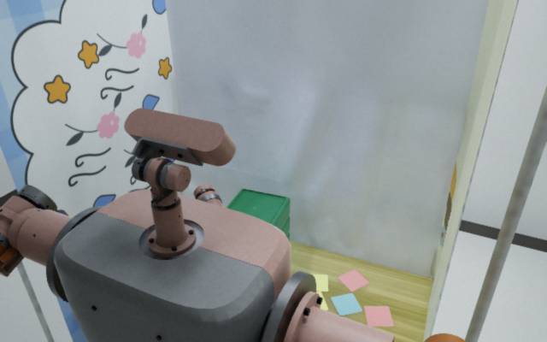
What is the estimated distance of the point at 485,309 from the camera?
0.58 metres

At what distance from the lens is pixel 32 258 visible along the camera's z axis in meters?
0.74

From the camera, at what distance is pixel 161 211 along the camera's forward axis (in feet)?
1.86

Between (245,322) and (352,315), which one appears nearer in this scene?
(245,322)

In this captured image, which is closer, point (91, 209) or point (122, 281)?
point (122, 281)

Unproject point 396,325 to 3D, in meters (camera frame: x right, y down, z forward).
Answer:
(0.362, 0.455, 1.272)

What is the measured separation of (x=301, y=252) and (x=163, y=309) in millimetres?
1071

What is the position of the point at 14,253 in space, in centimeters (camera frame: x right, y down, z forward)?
(-45.8, 14.6, 76.5)

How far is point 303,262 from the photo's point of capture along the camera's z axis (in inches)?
59.41

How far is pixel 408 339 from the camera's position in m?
1.23

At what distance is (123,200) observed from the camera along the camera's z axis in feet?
2.29

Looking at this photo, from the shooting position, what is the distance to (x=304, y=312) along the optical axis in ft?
1.81

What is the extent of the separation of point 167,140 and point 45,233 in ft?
1.09

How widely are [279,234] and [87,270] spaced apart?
0.857 ft

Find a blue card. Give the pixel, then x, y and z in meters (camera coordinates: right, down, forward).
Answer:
(349,304), at (0.237, 0.415, 1.339)

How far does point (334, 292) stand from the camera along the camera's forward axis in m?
1.38

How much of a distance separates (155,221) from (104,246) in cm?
8.5

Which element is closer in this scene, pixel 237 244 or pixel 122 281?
pixel 122 281

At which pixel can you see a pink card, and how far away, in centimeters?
[351,280], 142.9 centimeters
